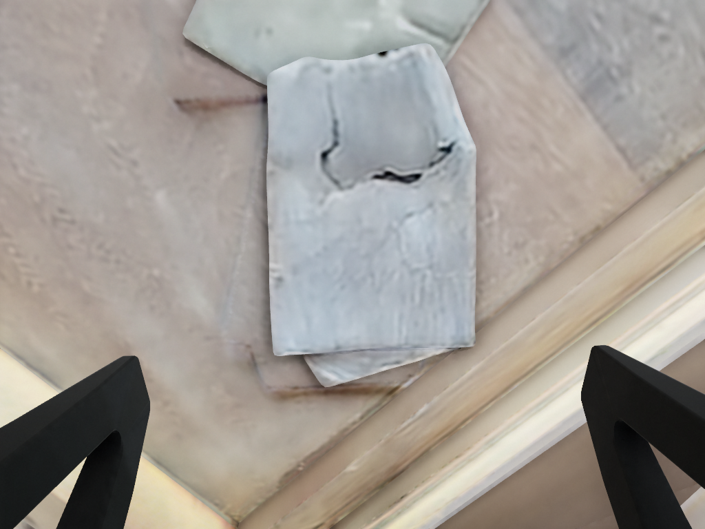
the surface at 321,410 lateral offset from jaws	0.014m to the left
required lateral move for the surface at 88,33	Left
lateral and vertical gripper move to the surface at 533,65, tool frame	0.055m to the right; 0.039m up
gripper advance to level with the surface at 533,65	0.099m
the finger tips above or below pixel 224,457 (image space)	Above
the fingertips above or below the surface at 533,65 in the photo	Below
